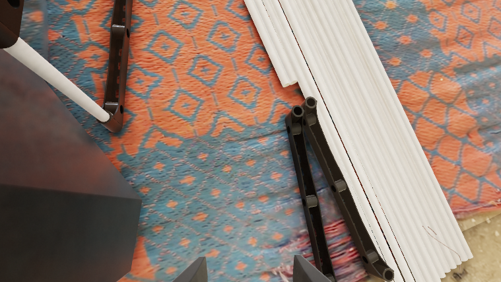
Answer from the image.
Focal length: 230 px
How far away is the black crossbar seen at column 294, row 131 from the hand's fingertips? 28.8 centimeters from the fingertips.
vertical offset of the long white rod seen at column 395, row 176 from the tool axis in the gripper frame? It's 6.5 centimeters down in the gripper's frame.
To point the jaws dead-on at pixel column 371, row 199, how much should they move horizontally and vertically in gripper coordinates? The gripper should go 20.0 centimeters right and 9.8 centimeters down.
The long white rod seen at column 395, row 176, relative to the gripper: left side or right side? Pretty sure it's right.
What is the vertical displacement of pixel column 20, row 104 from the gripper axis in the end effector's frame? Moving 6.3 centimeters up aligns it.
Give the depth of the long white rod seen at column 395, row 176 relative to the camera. Somewhere near 39.0 centimeters.
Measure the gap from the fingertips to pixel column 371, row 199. Pixel column 371, row 199 is 33.6 centimeters away.
